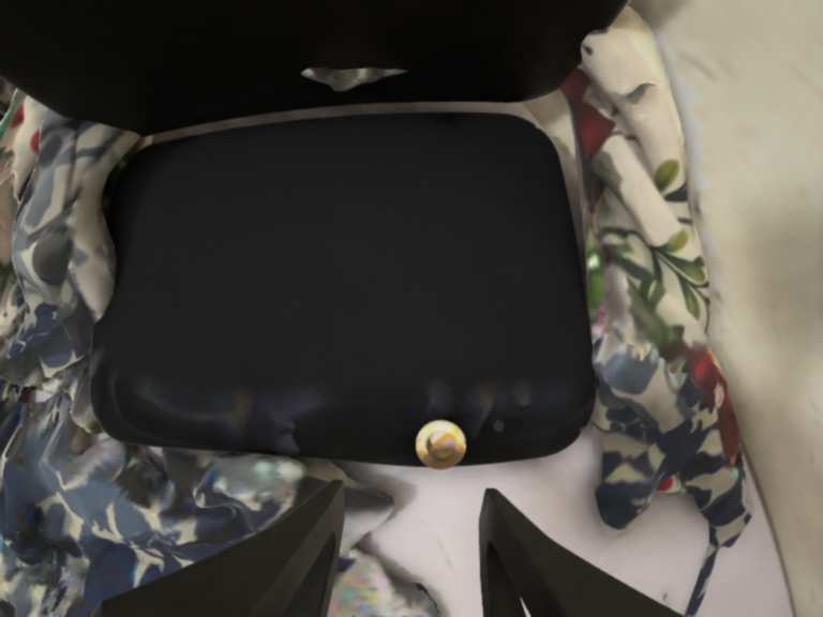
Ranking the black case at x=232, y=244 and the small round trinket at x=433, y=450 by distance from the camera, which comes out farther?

the black case

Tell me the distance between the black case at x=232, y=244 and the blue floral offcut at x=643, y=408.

18.9 cm

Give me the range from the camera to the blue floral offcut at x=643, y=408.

15.1 cm

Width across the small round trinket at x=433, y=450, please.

1.8 cm

